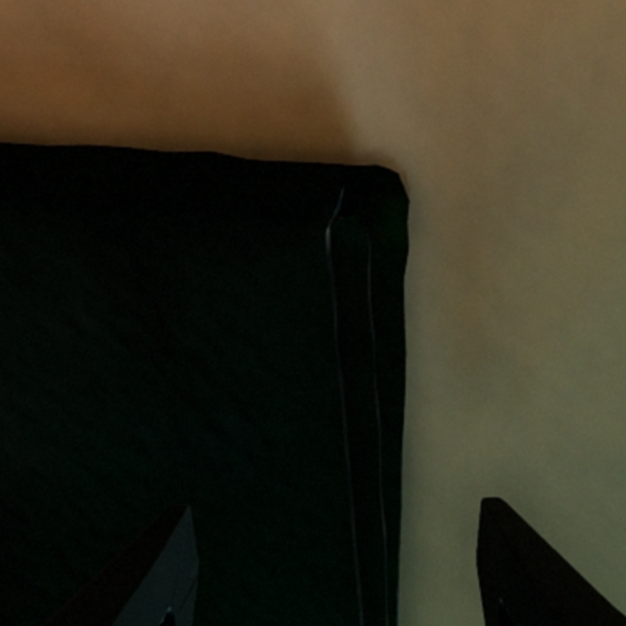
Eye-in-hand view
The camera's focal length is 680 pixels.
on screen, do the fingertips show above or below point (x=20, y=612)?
above
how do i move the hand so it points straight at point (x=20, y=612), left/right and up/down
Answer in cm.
left: 6.2 centimetres; down: 3.4 centimetres
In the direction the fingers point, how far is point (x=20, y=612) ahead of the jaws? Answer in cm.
about 1.3 centimetres
